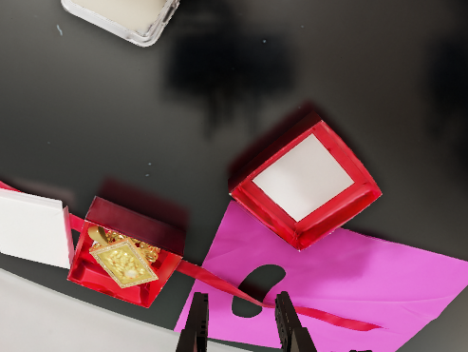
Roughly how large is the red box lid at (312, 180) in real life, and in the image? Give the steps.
True size ≈ 8.1 cm
Edge pixels: (261, 222), (351, 149)
Apparent size = √((351 − 261)² + (222 − 149)²) = 116 px
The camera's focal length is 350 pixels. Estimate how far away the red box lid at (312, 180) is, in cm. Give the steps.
Depth = focal length × true size ÷ apparent size = 350 × 8.1 ÷ 116 = 24.4 cm
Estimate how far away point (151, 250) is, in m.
0.274
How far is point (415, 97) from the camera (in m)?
0.209
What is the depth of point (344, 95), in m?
0.211
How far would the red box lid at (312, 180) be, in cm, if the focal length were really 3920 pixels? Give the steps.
Depth = focal length × true size ÷ apparent size = 3920 × 8.1 ÷ 116 = 273.7 cm
